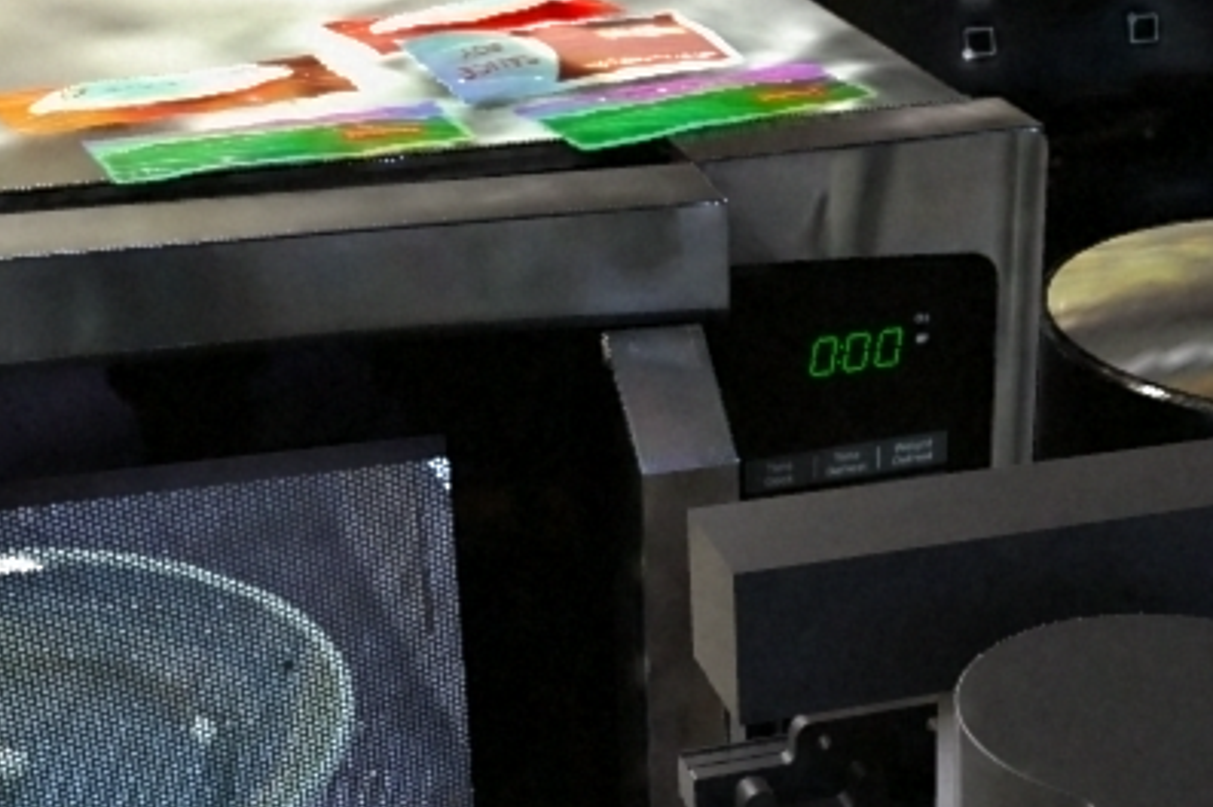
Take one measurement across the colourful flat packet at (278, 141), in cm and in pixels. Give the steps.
Physical size ≈ 8.7 cm
Edge pixels: (101, 162), (458, 121)
Size in pixels = sqrt((458 - 101)^2 + (162 - 121)^2) = 359 px
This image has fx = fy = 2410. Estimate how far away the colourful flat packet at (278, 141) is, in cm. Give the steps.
Distance = focal length * physical size / size in pixels = 2410 * 8.7 / 359 = 58.4 cm
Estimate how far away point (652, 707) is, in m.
0.590
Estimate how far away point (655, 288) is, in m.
0.573
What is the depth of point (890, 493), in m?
0.375
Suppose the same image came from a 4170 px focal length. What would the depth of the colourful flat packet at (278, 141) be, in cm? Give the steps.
Distance = focal length * physical size / size in pixels = 4170 * 8.7 / 359 = 101.1 cm
